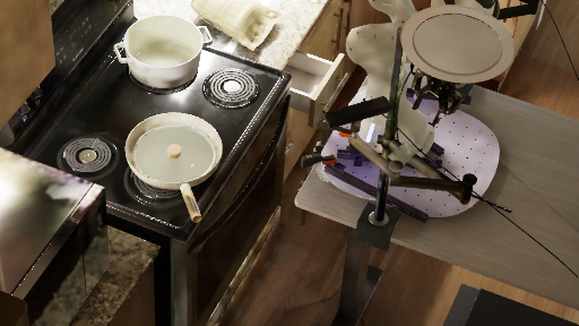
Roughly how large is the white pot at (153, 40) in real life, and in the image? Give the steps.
Physical span ≈ 25.6 cm
Edges: (127, 29), (198, 68)
Apparent span = √((198 - 127)² + (68 - 29)²) = 81 px
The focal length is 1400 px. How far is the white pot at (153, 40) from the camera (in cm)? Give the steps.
Distance = focal length · physical span / apparent span = 1400 · 25.6 / 81 = 442.5 cm
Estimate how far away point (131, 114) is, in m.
4.340
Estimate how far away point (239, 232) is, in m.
4.541
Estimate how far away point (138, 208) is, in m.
4.084
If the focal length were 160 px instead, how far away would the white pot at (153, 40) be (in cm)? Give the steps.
Distance = focal length · physical span / apparent span = 160 · 25.6 / 81 = 50.6 cm
